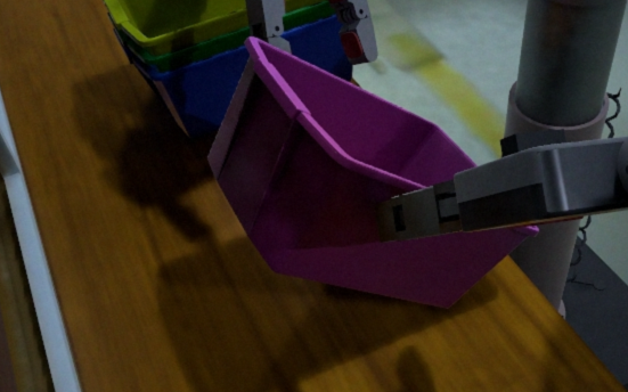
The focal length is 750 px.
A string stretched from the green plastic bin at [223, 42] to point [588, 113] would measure five hundred seventy millimetres.
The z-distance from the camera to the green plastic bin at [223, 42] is one thousand thirty millimetres.
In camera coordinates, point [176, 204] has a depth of one thousand thirty-seven millimetres.
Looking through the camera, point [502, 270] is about nine hundred seven millimetres away.
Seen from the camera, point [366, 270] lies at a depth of seven hundred forty-three millimetres.
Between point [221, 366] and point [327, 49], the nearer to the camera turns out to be point [221, 366].
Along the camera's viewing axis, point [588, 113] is one thousand one hundred fifty-two millimetres out.
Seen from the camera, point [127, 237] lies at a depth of one thousand two millimetres.
